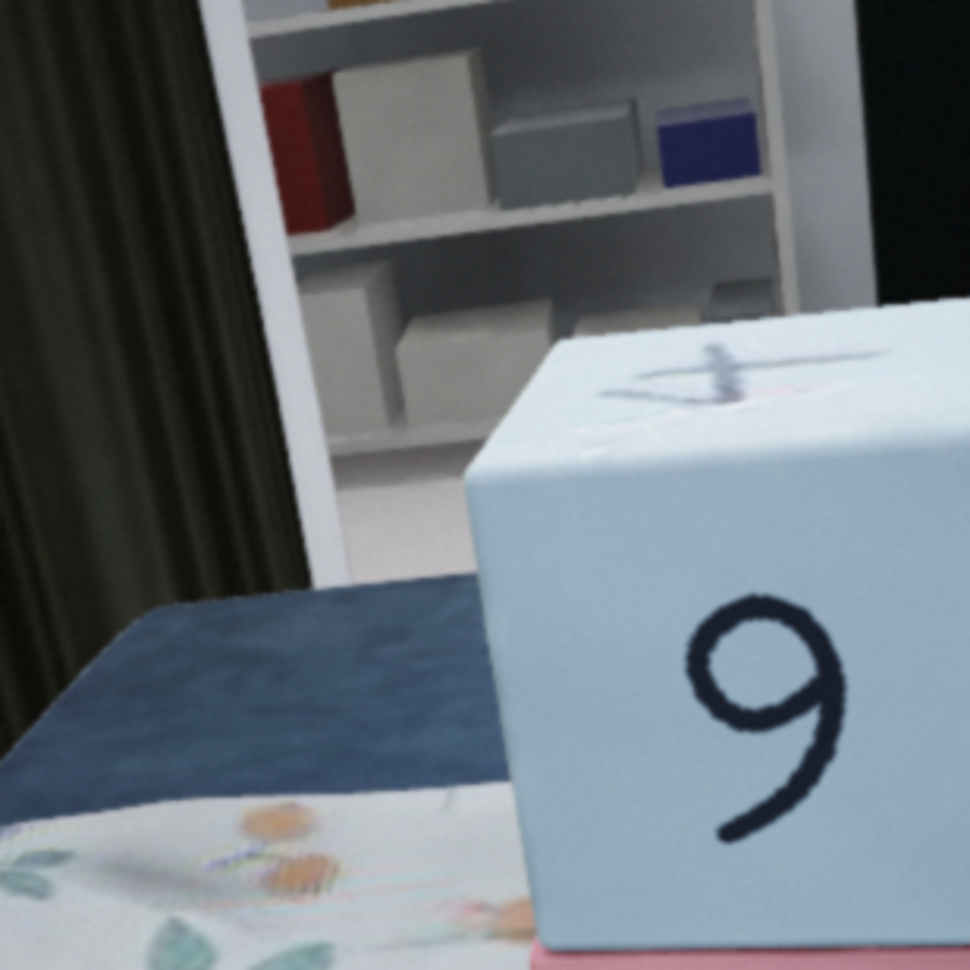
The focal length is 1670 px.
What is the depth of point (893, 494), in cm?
19.4
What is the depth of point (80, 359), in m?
0.936
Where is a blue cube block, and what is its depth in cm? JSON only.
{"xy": [723, 503], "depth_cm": 19.8}
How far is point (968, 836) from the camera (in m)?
0.208
